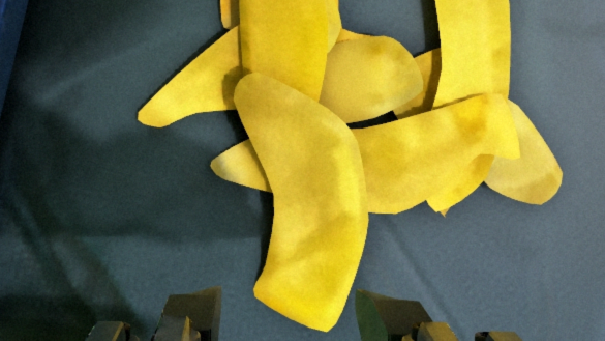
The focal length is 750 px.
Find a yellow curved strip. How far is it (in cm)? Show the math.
Position in the image: (297, 141)
Opposite edges: (294, 89), (319, 329)
Size in the image = sqrt((319 - 294)^2 + (329 - 89)^2) = 241 px
Actual size: about 9.5 cm
Depth = focal length * actual size / size in the image = 750 * 9.5 / 241 = 29.6 cm
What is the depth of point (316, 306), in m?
0.284
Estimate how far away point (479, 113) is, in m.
0.272
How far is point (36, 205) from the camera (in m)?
0.289
